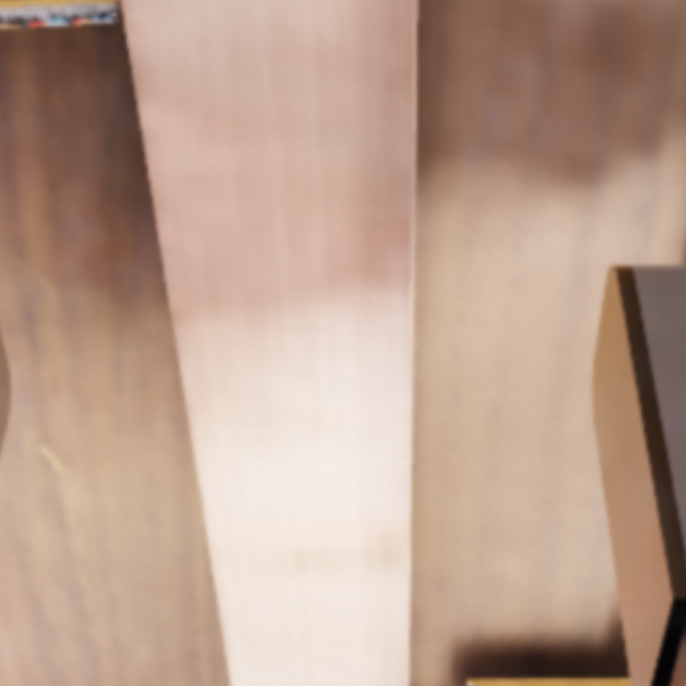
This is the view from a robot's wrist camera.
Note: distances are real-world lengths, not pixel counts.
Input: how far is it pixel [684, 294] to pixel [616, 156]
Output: It's about 3.6 cm.
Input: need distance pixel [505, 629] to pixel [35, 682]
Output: roughly 8.1 cm
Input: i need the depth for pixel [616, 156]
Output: About 16.3 cm from the camera.
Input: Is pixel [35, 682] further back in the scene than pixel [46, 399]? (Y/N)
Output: Y
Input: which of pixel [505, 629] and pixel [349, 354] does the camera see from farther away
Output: Pixel [505, 629] is the farther one.
